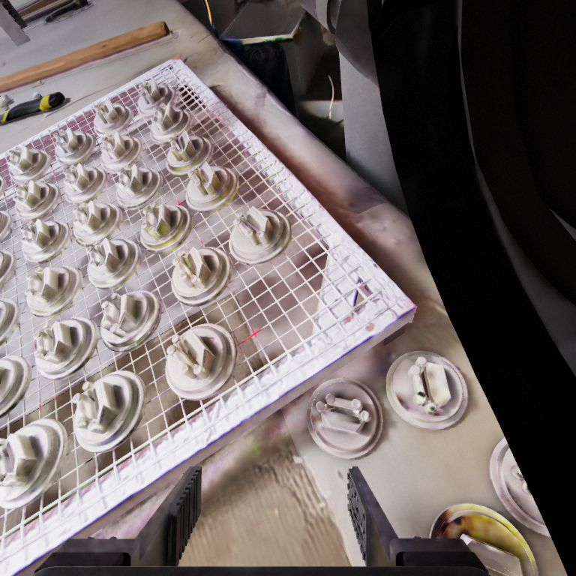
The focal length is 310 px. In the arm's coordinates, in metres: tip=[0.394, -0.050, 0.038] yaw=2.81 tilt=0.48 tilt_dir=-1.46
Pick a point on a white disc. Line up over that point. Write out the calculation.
White disc: at (196, 378)
Going straight down, the gripper lands at: (307, 477)
Gap right in the image ≈ -0.078 m
Gap up in the image ≈ 0.072 m
Image right, in the arm's axes = (cos(yaw), sin(yaw)) = (cos(2.81), sin(2.81)) = (-0.946, 0.326)
Image up, in the arm's axes = (-sin(yaw), cos(yaw)) = (-0.326, -0.946)
Move = gap right × image right + gap up × image up = -0.078 × (-0.946, 0.326) + 0.072 × (-0.326, -0.946) = (0.050, -0.094) m
New position = tip + move = (0.394, -0.050) + (0.050, -0.094) = (0.444, -0.144) m
Distance to move = √(0.050² + (-0.094)²) = 0.106 m
Lined up to begin with (within 0.02 m)? 0.106 ≥ 0.02, so no
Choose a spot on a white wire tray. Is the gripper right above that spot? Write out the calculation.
White wire tray: at (361, 333)
Going straight down, the gripper lands at: (307, 477)
Gap right in the image ≈ 0.058 m
Gap up in the image ≈ 0.102 m
Image right, in the arm's axes = (cos(yaw), sin(yaw)) = (cos(2.81), sin(2.81)) = (-0.946, 0.326)
Image up, in the arm's axes = (-sin(yaw), cos(yaw)) = (-0.326, -0.946)
Move = gap right × image right + gap up × image up = 0.058 × (-0.946, 0.326) + 0.102 × (-0.326, -0.946) = (-0.088, -0.078) m
New position = tip + move = (0.394, -0.050) + (-0.088, -0.078) = (0.306, -0.128) m
Distance to move = √((-0.088)² + (-0.078)²) = 0.118 m
Lined up (within 0.02 m)? 0.118 ≥ 0.02, so no
